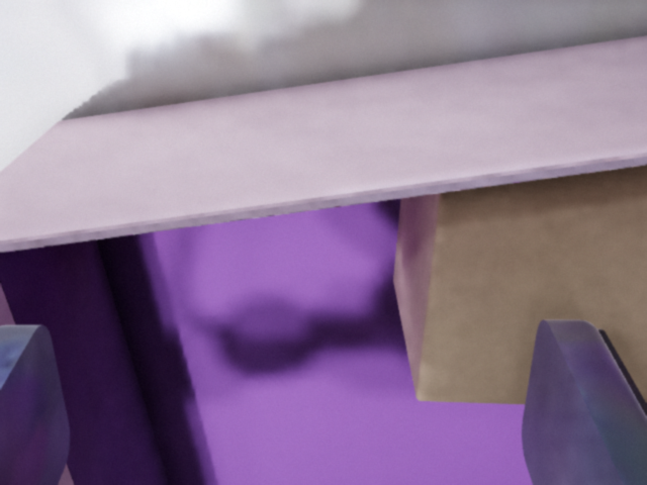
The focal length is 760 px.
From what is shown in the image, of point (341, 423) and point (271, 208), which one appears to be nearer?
point (271, 208)

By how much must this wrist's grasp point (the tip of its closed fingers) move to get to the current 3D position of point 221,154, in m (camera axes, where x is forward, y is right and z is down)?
(0.025, -0.013, -0.031)

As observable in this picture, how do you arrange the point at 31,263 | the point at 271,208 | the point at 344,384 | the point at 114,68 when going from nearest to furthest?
the point at 271,208, the point at 31,263, the point at 114,68, the point at 344,384

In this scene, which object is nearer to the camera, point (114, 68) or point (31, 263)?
point (31, 263)

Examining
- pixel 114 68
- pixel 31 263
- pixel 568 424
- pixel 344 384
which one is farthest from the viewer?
pixel 344 384

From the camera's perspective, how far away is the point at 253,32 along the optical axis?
0.530ft

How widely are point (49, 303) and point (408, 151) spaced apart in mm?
79

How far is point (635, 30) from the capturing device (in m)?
0.162

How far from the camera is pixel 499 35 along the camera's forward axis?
0.162 m

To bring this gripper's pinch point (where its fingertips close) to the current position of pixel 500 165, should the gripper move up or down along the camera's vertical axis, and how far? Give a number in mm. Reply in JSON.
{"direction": "up", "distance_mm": 27}

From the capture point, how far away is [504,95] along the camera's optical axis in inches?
5.33

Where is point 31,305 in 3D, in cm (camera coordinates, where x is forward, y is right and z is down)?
(14.1, -5.4, 1.2)

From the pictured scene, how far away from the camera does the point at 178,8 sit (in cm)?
15.9

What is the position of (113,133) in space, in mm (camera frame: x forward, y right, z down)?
(151, -42, -22)

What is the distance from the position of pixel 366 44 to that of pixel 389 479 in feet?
0.391

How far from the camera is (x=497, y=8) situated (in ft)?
0.524

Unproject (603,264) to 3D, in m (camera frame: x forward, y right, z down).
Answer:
(0.128, 0.048, 0.004)

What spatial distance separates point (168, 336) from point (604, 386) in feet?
0.429

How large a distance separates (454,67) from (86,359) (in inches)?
3.98

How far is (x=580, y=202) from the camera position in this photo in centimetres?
12.4

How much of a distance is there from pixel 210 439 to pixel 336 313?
0.169 ft

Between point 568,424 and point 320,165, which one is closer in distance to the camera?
point 568,424

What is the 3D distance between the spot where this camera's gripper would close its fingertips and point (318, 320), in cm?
8.6

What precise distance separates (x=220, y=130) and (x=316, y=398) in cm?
8.6

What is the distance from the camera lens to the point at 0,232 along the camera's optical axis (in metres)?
0.108

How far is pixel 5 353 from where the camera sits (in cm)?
8.6

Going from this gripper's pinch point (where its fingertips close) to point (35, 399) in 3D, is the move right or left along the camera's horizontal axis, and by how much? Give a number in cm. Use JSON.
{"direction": "left", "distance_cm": 3.1}
